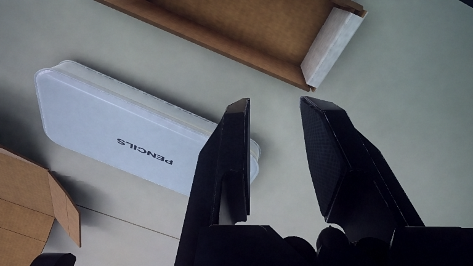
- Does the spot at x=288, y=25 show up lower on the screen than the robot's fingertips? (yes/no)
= no
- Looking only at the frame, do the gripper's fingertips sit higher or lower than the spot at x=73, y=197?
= higher
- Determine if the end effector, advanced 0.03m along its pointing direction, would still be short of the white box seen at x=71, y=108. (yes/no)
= yes
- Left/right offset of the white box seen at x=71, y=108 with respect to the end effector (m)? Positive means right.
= -0.162
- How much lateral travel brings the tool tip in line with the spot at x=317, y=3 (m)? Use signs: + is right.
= 0.032
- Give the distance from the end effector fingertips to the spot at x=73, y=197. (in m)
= 0.367
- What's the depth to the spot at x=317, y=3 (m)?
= 0.143
